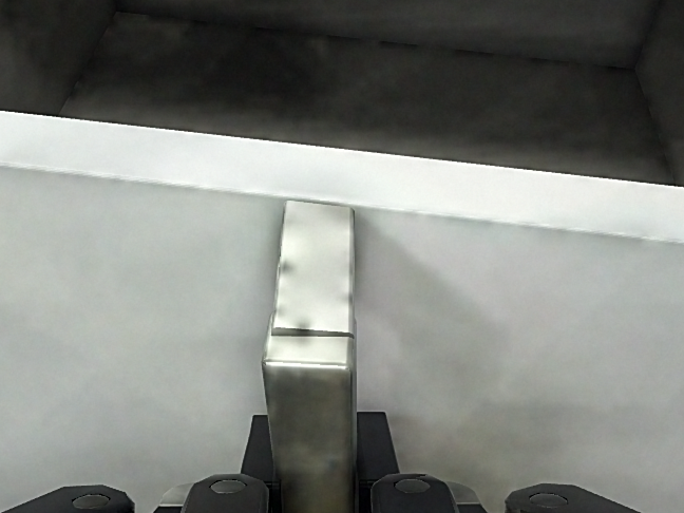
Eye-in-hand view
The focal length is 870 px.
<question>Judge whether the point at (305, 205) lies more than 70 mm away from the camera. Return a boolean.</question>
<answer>true</answer>
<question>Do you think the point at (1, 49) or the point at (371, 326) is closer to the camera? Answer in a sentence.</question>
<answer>The point at (371, 326) is closer to the camera.</answer>
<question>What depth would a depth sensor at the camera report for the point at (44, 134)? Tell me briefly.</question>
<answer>145 mm.</answer>
